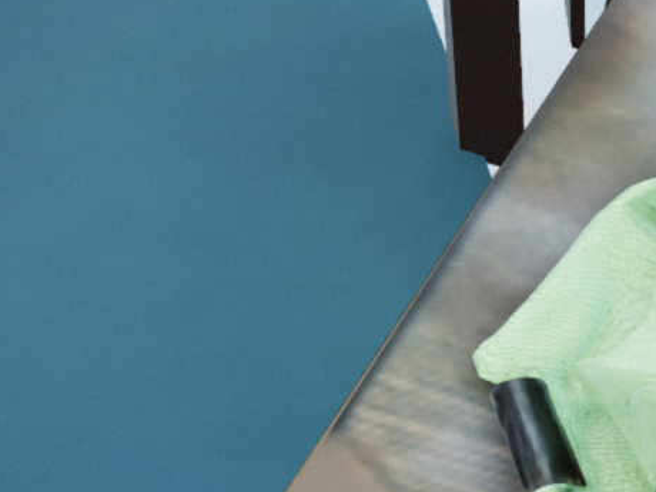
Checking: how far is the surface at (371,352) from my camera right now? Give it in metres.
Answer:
1.83
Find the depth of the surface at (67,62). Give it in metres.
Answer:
2.07
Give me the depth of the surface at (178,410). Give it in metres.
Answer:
1.81
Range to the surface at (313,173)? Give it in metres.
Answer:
1.96
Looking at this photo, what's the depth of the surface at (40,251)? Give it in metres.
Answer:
1.93
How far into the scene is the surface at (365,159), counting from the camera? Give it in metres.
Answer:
1.97
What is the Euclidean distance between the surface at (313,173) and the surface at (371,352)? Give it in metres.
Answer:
0.18
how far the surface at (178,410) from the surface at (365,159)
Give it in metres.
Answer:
0.27
